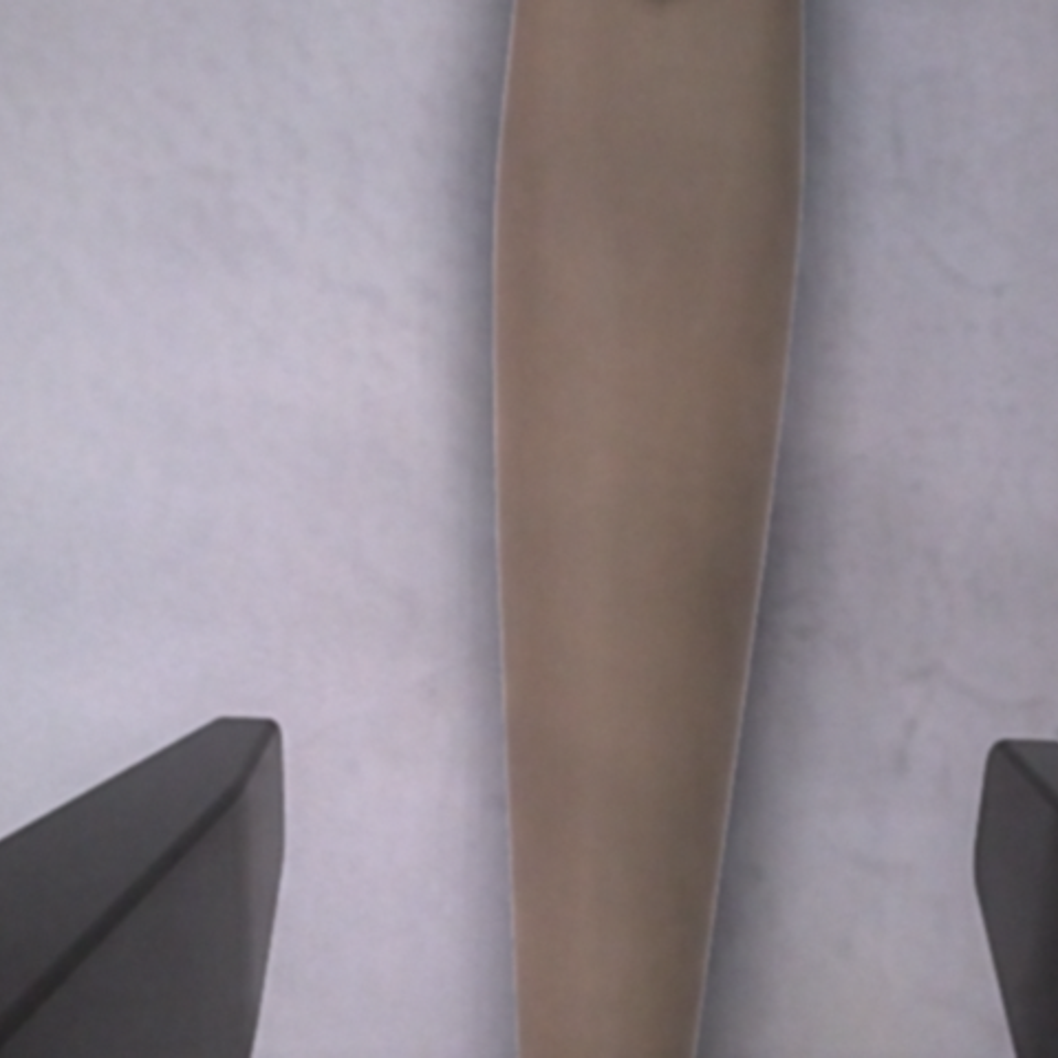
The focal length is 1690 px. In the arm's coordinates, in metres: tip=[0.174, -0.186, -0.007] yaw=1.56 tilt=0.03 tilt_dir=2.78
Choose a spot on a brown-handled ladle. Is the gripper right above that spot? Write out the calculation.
Brown-handled ladle: pixel (679, 181)
Where the gripper would land: (608, 656)
Offset right in the image ≈ 0.004 m
Offset up in the image ≈ 0.037 m
Image right, in the arm's axes = (cos(yaw), sin(yaw)) = (cos(1.56), sin(1.56)) = (0.011, 1.000)
Image up, in the arm's axes = (-sin(yaw), cos(yaw)) = (-1.000, 0.011)
Move = offset right × image right + offset up × image up = 0.004 × (0.011, 1.000) + 0.037 × (-1.000, 0.011) = (-0.037, 0.004) m
Goal = tip + move = (0.174, -0.186) + (-0.037, 0.004) = (0.137, -0.182) m
Distance to move = √((-0.037)² + 0.004²) = 0.037 m
Lined up (within 0.02 m)? 0.037 ≥ 0.02, so no
